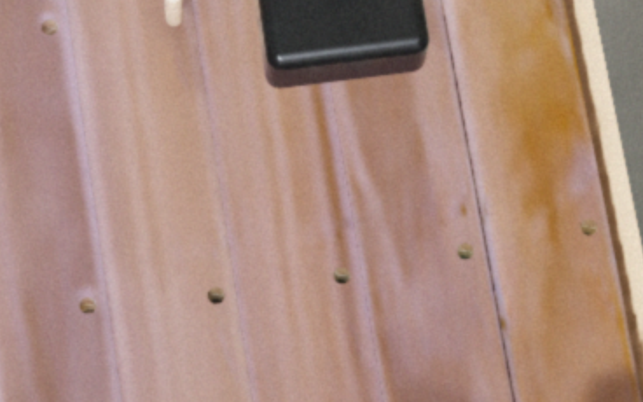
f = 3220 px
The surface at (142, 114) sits 103.2 centimeters from the camera.
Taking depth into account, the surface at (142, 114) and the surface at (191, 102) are 1.6 centimeters apart.
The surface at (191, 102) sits 103.3 centimeters from the camera.
